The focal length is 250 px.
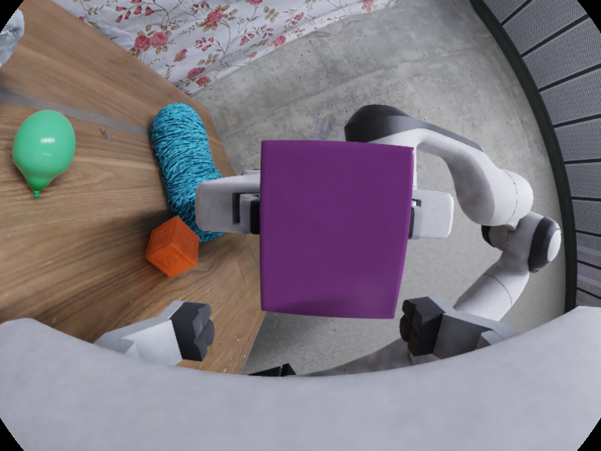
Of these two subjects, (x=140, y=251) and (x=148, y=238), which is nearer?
(x=140, y=251)

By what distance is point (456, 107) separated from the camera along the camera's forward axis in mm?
824

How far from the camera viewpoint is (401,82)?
83.0cm

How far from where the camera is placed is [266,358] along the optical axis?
1.006 metres

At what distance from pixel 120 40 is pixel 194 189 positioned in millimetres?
458

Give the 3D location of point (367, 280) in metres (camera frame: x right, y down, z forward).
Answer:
(0.032, 0.026, 0.113)

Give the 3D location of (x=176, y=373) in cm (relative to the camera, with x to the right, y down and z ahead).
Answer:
(-2.4, 2.8, 3.7)

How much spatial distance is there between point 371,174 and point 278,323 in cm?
98.5

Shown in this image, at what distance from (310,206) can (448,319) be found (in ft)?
0.239

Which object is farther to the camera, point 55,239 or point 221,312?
point 221,312

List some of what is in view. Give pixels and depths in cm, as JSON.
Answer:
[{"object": "green balloon", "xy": [52, 129], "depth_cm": 11.8}, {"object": "orange block", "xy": [171, 247], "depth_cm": 28.1}]

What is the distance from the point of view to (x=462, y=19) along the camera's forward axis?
0.747 m

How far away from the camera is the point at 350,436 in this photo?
0.025m

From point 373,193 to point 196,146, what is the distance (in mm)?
379

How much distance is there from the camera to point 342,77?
84.5cm

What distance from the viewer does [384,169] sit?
4.09 inches

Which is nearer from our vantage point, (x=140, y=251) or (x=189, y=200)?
(x=140, y=251)

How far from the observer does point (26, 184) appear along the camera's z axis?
0.416ft
